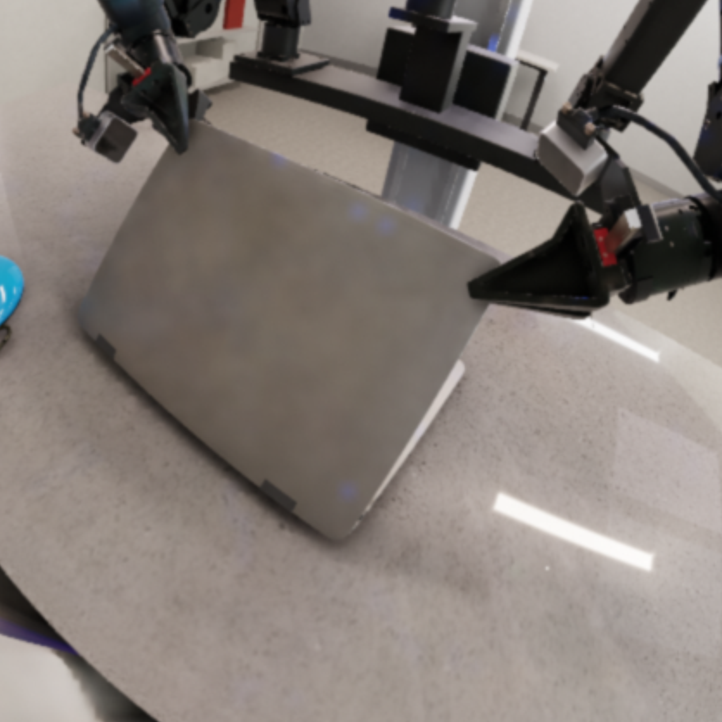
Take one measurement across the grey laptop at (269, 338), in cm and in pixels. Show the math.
Real size ≈ 21.1 cm
Edge pixels: (208, 445), (355, 188)
Size in pixels = √((355 - 208)² + (445 - 188)²) = 296 px
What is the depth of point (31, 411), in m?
0.301
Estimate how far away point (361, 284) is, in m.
0.299
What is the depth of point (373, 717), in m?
0.196
